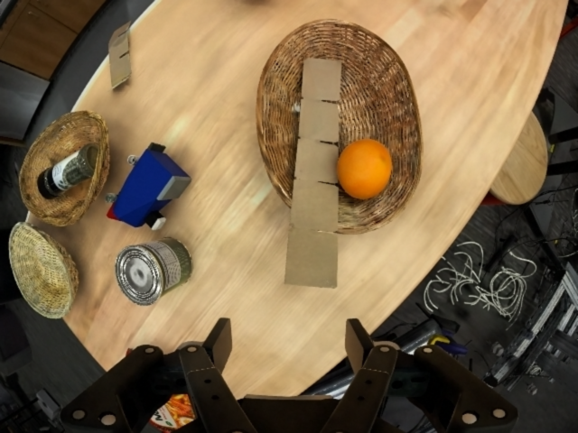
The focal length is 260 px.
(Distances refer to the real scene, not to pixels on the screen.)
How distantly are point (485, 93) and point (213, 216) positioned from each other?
1.310 ft

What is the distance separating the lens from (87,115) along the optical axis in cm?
25.5

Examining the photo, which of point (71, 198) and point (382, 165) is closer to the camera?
point (382, 165)

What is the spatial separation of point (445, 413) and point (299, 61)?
0.32 metres

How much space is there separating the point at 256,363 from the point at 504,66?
0.56 m

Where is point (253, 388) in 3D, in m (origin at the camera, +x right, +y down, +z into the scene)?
(-0.051, 0.245, 0.317)

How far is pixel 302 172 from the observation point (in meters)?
0.25

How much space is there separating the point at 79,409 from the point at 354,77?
0.34 metres

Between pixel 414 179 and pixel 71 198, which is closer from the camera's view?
pixel 414 179

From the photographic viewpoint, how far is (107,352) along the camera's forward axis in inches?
13.59

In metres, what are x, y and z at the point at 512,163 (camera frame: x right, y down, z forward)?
(0.621, -0.147, 0.535)

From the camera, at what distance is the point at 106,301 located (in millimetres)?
337

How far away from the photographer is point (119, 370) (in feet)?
0.24

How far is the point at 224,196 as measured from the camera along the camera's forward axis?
1.000ft

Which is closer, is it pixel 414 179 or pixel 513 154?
pixel 414 179

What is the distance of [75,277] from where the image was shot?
0.31 meters

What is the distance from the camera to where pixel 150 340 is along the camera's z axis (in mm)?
330

